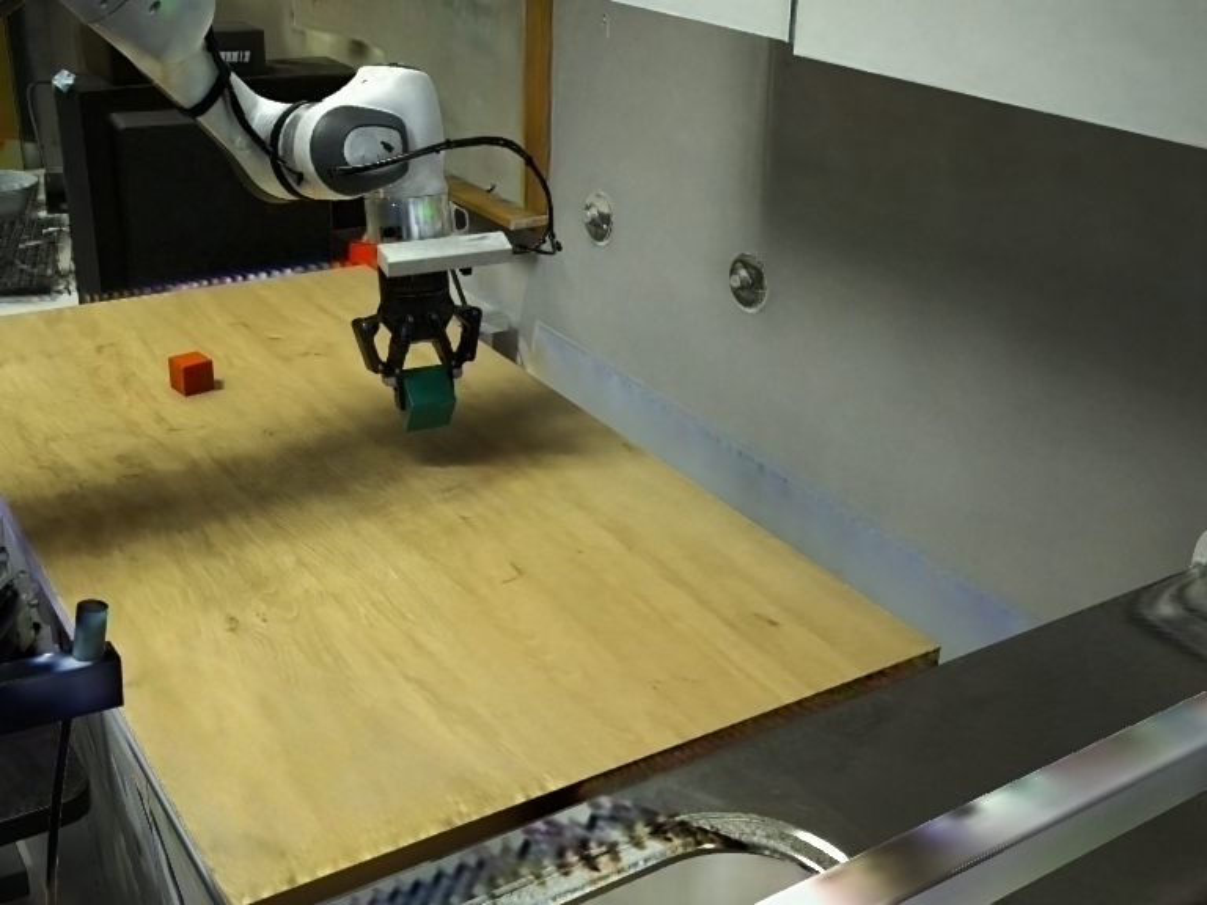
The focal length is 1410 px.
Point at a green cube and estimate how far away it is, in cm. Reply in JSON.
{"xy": [428, 406], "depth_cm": 150.4}
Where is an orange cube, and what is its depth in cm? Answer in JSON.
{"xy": [187, 371], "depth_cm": 167.7}
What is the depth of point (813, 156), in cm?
179.5
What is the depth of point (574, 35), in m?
2.169
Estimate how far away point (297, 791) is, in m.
1.040
